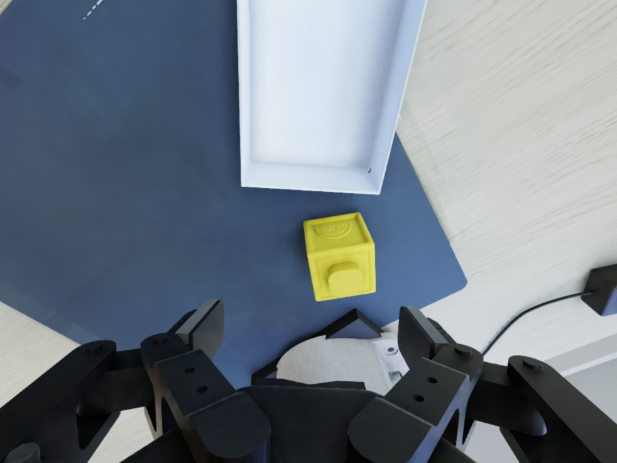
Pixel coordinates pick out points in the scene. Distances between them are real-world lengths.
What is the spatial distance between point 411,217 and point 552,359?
126.1 cm

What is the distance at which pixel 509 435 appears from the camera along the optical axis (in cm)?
9.0

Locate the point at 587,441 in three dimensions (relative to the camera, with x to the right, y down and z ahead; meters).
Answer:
(0.060, 0.045, 0.063)

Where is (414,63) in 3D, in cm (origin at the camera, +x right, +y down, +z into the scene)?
(7.4, -11.7, 20.7)

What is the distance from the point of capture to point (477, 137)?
9.40 inches

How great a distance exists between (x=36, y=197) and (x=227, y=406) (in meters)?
0.275

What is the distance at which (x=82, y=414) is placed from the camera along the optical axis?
0.296 feet

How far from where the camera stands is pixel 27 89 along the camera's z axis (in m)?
0.197

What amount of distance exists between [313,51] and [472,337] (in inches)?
14.75

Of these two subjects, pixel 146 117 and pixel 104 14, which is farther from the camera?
pixel 146 117

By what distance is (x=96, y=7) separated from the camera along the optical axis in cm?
17.7

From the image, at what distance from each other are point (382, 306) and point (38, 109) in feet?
1.130

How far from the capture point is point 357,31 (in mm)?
192

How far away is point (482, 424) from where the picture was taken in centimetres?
111.6

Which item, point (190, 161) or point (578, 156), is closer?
point (190, 161)

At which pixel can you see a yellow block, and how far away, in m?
(343, 270), 0.221 m

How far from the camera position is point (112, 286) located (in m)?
0.290

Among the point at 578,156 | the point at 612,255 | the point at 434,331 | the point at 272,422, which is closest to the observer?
the point at 272,422
